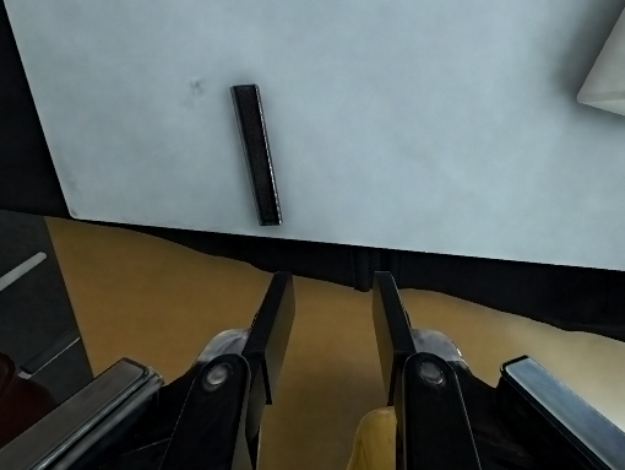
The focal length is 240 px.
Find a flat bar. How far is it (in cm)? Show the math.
Position in the image: (267, 211)
Edge pixels: (244, 84), (269, 225)
Size in pixels = √((269 - 244)² + (225 - 84)²) = 143 px
Real size ≈ 5.8 cm
Depth = focal length · real size / size in pixels = 240 · 5.8 / 143 = 9.7 cm
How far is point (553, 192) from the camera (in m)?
0.109
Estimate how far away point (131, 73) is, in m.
0.092
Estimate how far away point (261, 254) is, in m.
0.119
